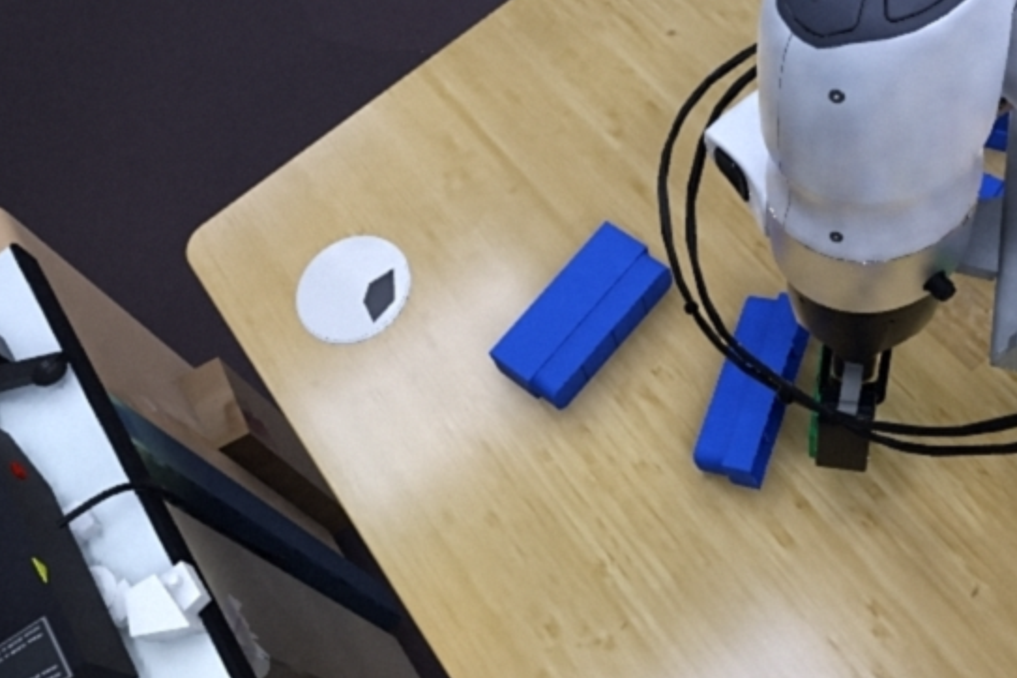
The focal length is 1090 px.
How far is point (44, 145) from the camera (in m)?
2.109
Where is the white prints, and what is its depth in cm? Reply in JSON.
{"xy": [163, 598], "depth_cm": 71.2}
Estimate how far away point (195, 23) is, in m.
2.120
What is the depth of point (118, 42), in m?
2.158
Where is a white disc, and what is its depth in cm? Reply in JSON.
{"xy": [334, 287], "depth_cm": 83.9}
